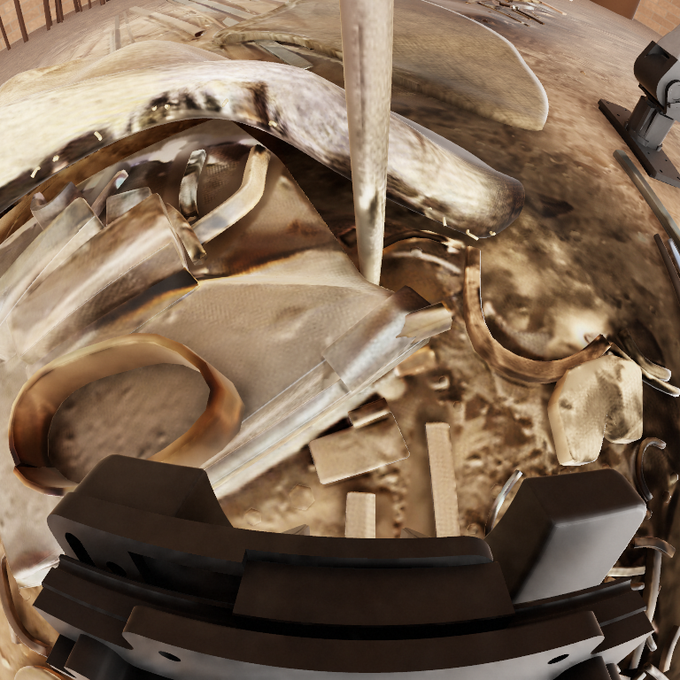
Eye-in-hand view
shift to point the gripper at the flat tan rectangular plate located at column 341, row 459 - Left by 8mm, up by 0mm
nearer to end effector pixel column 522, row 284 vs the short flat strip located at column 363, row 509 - The short flat strip located at column 363, row 509
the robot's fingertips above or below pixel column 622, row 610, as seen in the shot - Above
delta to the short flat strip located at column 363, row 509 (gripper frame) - Right by 4mm, down by 18mm, forward by 33mm
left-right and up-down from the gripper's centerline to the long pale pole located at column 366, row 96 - Right by 4mm, up by 171mm
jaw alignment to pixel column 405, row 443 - Right by 27mm, up by 5mm
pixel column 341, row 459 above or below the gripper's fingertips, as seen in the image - Above
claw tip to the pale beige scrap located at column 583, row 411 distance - 155mm
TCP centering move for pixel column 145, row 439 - Left by 93mm, up by 39mm
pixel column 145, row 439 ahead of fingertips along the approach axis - 9mm
